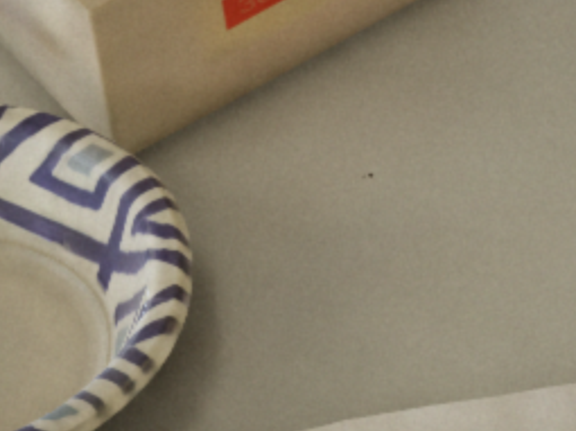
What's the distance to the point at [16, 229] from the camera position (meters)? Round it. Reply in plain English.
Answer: I'd estimate 1.6 m.
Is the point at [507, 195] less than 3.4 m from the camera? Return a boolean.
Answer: True
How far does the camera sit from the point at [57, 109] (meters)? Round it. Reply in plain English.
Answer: Roughly 1.7 m.
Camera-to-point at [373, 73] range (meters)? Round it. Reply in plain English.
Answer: It's roughly 1.7 m from the lens.
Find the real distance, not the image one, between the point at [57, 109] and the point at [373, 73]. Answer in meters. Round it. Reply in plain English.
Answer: Just about 0.1 m.
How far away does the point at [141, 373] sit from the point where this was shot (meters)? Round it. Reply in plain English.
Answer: It's roughly 1.6 m from the lens.
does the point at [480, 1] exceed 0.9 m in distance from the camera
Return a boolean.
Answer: True
